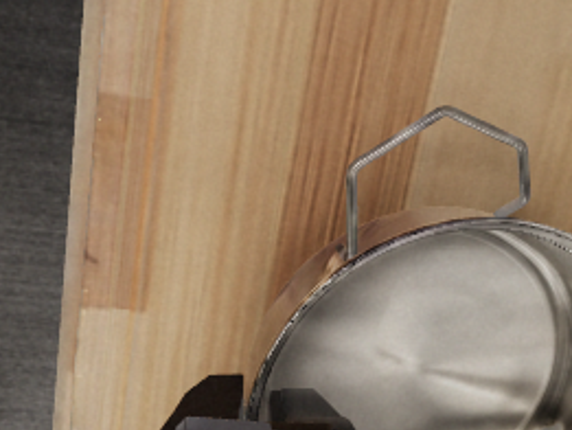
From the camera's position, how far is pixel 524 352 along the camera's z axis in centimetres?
24.5

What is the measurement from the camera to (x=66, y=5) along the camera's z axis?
70.9 cm

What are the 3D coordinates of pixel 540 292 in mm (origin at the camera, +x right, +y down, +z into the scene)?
(67, 21, 240)

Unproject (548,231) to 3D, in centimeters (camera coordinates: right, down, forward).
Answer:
(5.8, 0.4, 20.3)

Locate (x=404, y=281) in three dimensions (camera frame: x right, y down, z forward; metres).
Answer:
(0.030, 0.017, 0.230)

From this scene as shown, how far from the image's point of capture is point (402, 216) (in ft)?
0.703

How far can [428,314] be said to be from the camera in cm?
23.4

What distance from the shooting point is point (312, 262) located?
21.4cm

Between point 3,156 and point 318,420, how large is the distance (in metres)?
0.614

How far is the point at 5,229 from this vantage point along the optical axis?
75.0cm

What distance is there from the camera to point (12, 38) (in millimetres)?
708

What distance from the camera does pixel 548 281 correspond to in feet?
0.782

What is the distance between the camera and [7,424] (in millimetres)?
801
